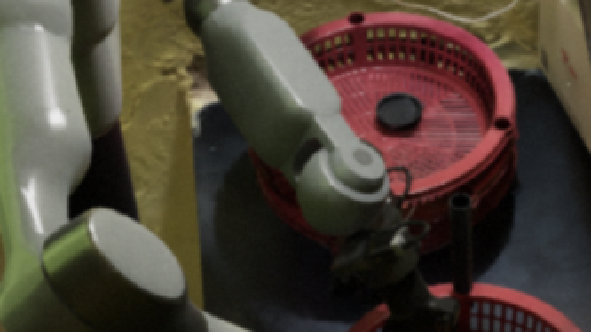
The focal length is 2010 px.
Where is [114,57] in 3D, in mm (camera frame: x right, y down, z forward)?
(-182, -109, 2023)

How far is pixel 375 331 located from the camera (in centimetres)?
224.8

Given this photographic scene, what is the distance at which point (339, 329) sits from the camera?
2334 millimetres

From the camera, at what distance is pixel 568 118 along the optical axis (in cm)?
254.4

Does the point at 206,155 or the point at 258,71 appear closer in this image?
the point at 258,71

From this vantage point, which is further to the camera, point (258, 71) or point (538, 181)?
point (538, 181)

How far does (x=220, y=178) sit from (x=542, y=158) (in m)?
0.40

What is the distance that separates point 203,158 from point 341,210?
49.2cm

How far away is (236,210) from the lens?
2479mm

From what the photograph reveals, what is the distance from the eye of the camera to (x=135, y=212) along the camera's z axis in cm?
225.9

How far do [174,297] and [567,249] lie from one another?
97.6 centimetres

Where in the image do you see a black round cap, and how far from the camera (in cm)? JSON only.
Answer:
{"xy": [394, 116], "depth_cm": 239.2}

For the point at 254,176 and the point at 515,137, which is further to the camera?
the point at 254,176

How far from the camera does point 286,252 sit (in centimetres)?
242.3

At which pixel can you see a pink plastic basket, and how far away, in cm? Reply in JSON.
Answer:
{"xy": [416, 77], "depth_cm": 245.4}

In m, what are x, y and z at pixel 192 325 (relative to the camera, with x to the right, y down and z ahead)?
(-0.080, 0.124, 1.554)

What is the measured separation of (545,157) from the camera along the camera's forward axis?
2500 mm

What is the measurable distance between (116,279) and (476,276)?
0.97m

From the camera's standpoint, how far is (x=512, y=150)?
2335 mm
